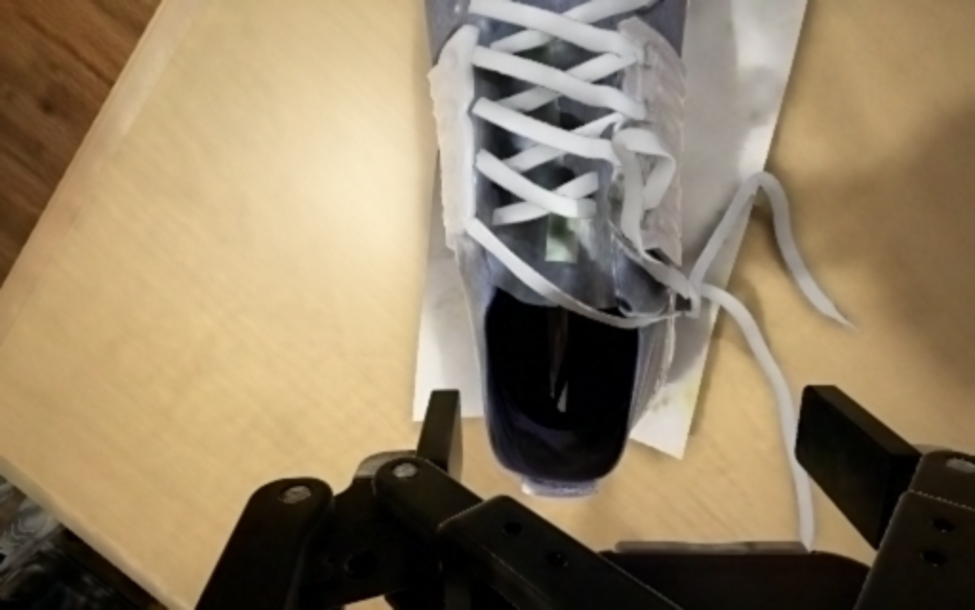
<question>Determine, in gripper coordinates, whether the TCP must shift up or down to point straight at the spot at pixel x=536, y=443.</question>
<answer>down</answer>
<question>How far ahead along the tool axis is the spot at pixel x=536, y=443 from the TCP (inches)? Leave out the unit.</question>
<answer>2.3</answer>
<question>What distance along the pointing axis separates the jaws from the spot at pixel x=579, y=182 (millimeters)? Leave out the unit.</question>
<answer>24</answer>
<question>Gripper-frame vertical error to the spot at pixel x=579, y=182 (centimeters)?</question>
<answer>5.7 up</answer>
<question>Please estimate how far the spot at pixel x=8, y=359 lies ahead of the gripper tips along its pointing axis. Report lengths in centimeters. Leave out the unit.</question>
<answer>16.9</answer>
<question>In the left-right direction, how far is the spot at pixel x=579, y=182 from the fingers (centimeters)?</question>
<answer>1.1 left</answer>
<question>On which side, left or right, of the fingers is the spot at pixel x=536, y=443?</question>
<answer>left</answer>
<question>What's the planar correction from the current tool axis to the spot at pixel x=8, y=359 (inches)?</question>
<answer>12.9 left / 2.3 down</answer>
